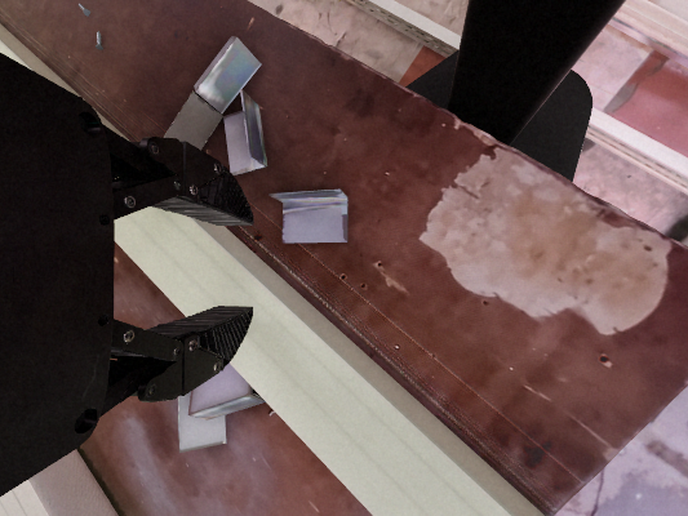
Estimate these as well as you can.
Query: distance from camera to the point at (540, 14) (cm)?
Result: 30.1 centimeters
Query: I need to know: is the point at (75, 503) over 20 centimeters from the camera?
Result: yep
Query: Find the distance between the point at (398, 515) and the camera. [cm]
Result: 17.3 centimeters
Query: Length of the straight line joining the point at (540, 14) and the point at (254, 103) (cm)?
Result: 31.8 centimeters
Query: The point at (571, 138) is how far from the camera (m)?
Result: 0.660 meters
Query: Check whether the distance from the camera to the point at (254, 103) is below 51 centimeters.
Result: yep
